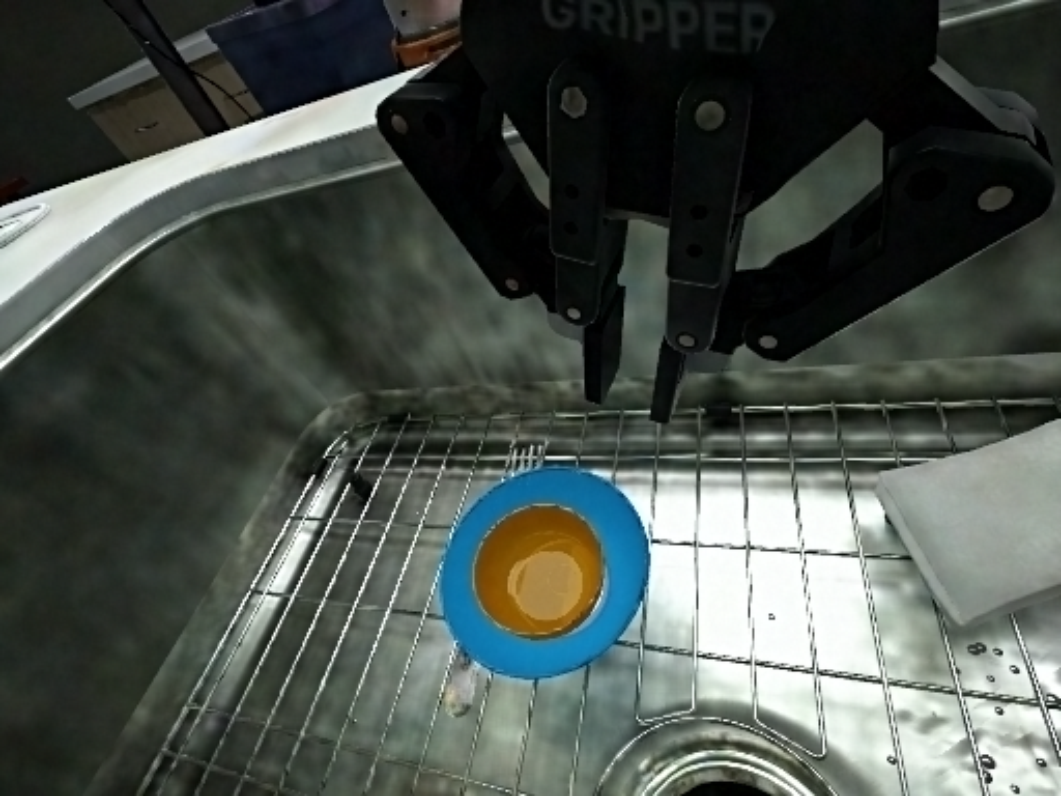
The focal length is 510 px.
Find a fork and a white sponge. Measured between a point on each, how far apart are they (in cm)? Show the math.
Fork: pixel (469, 670), depth ≈ 28.4 cm
White sponge: pixel (972, 562), depth ≈ 23.1 cm
Offset in the image plane ≈ 24.5 cm
Depth offset = 28.4 - 23.1 = 5.3 cm
Total distance = √(offset in the image plane² + depth offset²) = √(24.5² + 5.3²) = 25.1 cm
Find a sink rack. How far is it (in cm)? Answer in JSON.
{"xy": [318, 469], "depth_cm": 44.1}
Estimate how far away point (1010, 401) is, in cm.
29.5
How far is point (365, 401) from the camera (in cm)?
47.9
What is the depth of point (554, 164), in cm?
10.7
